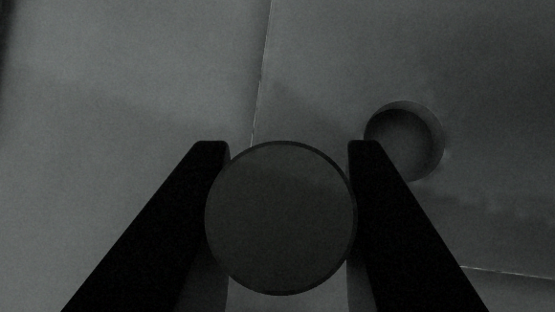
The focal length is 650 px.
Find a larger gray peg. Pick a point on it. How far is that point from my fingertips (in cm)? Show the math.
Where the fingertips would meet: at (281, 166), depth ≈ 8.9 cm
Larger gray peg: at (292, 223), depth ≈ 6.8 cm
Ahead = object depth - fingertip depth = 6.8 - 8.9 = -2.1 cm
Right of the fingertips ≈ 0.2 cm
Down from the fingertips ≈ 0.4 cm
Distance = √(ahead² + right² + down²) = √((-2.1)² + 0.2² + 0.4²) = 2.1 cm
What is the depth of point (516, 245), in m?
0.133
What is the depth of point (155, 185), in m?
0.148
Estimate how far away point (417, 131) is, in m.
0.150
